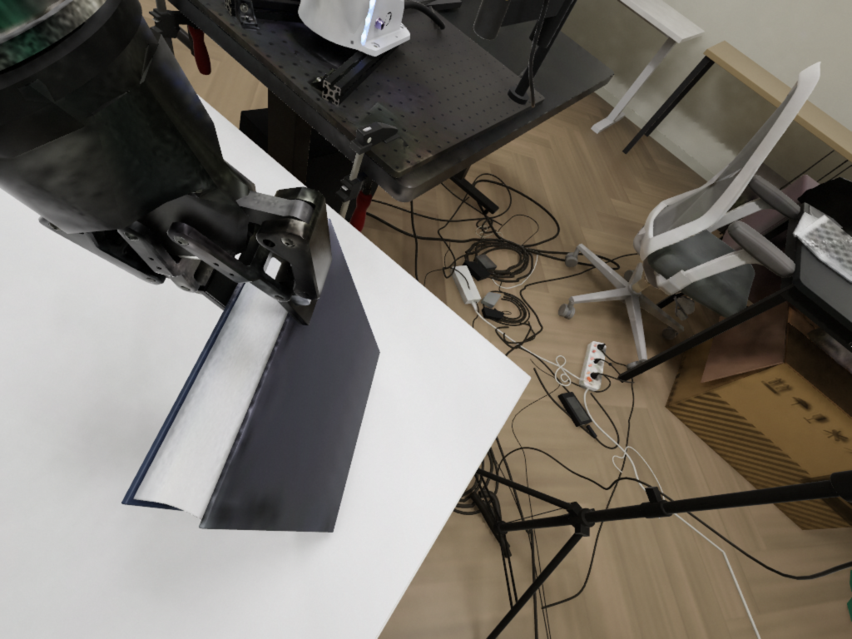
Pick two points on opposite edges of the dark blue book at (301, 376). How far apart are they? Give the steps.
Real size ≈ 20.9 cm
Endpoints: (221, 529), (353, 280)
Size in the image = √((353 - 221)² + (529 - 280)²) = 282 px
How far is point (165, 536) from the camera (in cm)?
35.2
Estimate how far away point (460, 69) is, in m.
0.866
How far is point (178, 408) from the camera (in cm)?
21.2
